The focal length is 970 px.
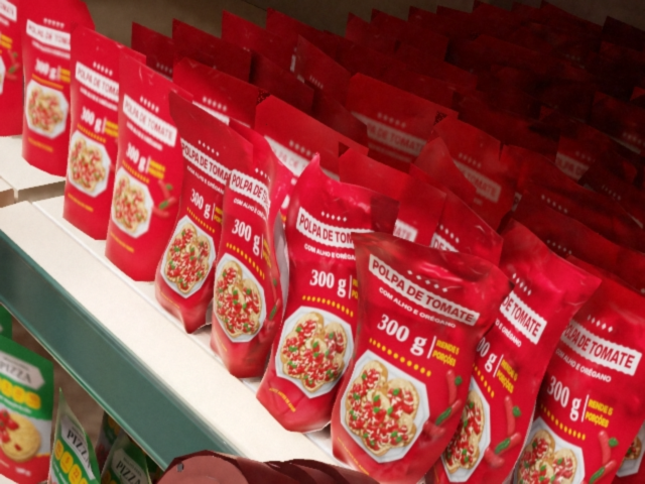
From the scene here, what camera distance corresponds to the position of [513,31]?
101.9 centimetres

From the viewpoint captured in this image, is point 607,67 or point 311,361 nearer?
point 311,361

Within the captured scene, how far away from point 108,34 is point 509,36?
2.108 ft

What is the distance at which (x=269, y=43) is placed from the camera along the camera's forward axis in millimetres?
899

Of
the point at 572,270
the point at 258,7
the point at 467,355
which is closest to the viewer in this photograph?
the point at 572,270

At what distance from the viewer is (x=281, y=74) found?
804 mm

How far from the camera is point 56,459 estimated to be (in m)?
1.013

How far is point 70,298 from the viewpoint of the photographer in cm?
77.9

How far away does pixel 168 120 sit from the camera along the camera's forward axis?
751 millimetres

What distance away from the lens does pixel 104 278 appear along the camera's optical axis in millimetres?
805

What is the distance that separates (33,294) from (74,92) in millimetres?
184

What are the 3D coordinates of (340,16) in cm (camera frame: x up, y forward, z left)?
(34.9, 150.3, -2.7)

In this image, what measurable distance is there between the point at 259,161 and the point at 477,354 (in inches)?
7.95

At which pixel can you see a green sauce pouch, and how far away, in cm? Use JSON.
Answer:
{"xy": [75, 441], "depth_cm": 99.6}

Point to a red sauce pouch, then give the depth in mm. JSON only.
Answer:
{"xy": [179, 256], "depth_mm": 752}

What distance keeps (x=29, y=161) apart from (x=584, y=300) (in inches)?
25.41

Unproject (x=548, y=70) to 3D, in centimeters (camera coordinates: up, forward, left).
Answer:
(16.8, 95.0, -22.2)

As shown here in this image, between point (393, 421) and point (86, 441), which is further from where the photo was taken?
point (86, 441)

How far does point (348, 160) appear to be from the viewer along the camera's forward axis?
0.698m
